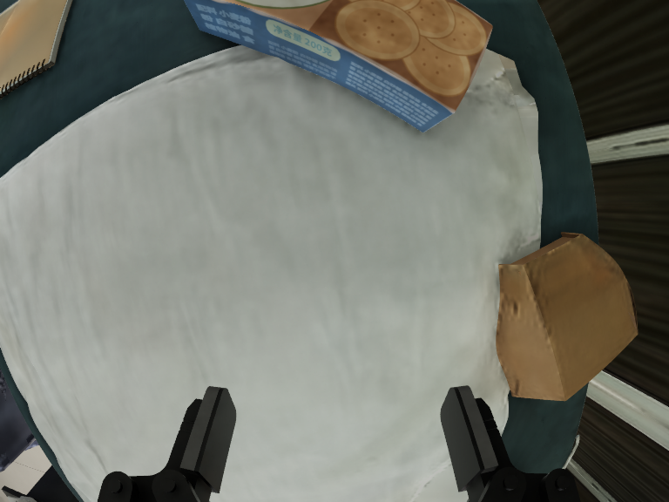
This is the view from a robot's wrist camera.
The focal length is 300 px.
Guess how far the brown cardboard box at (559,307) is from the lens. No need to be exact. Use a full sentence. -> Relative to the camera, the brown cardboard box at (559,307) sits at a depth of 19 centimeters.
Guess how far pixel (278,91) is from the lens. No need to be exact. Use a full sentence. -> Relative to the camera, pixel (278,91) sits at a depth of 19 centimeters.
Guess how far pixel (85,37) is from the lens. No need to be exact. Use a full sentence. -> Relative to the camera, pixel (85,37) sits at a depth of 17 centimeters.
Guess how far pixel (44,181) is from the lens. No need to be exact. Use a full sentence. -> Relative to the camera, pixel (44,181) sits at a depth of 18 centimeters.
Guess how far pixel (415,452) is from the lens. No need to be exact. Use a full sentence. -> Relative to the camera, pixel (415,452) sits at a depth of 24 centimeters.
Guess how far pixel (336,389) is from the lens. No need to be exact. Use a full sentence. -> Relative to the camera, pixel (336,389) sits at a depth of 22 centimeters.
